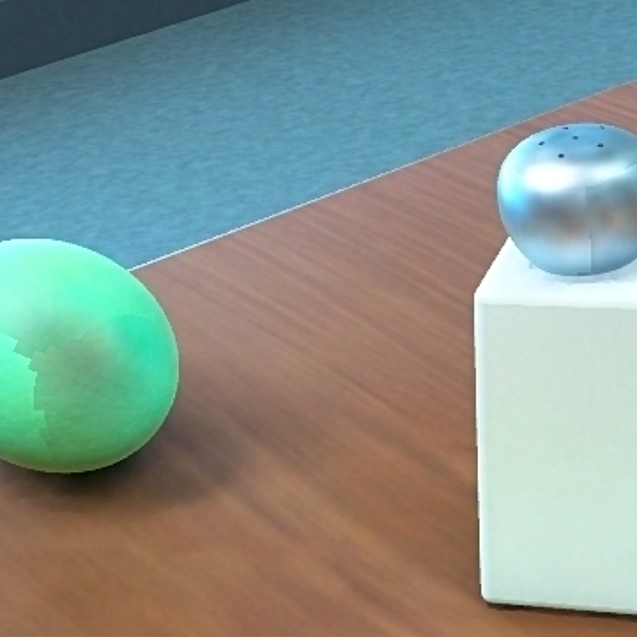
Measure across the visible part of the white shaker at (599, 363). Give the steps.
Physical size: about 7.8 cm
Opposite edges: (594, 124), (606, 611)
Apparent size = sqrt((606 - 594)^2 + (611 - 124)^2) = 487 px
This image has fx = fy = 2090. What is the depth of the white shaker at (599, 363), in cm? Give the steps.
Distance = focal length * physical size / apparent size = 2090 * 7.8 / 487 = 33.5 cm
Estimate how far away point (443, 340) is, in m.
0.424
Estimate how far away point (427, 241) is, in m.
0.468
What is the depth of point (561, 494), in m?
0.325
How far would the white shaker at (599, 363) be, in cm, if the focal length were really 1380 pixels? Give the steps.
Distance = focal length * physical size / apparent size = 1380 * 7.8 / 487 = 22.1 cm
